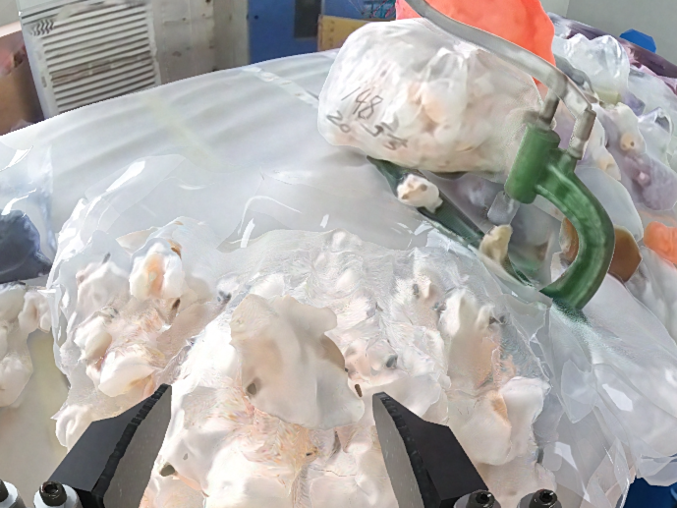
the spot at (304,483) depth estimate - 17.0cm
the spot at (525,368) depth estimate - 24.8cm
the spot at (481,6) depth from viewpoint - 51.8cm
